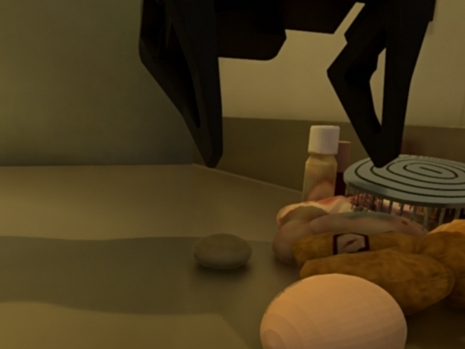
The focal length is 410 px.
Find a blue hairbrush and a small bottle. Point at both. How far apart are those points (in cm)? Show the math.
Blue hairbrush: at (406, 177), depth ≈ 29.0 cm
Small bottle: at (317, 163), depth ≈ 38.7 cm
Difference across the image ≈ 5.0 cm
Depth difference = 38.7 − 29.0 = 9.7 cm
Distance = √(difference across the image² + depth difference²) = √(5.0² + 9.7²) = 10.9 cm
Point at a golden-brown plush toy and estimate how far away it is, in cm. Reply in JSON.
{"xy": [445, 268], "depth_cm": 20.5}
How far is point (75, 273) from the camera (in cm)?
24.0
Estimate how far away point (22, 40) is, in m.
0.64
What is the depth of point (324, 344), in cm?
13.3
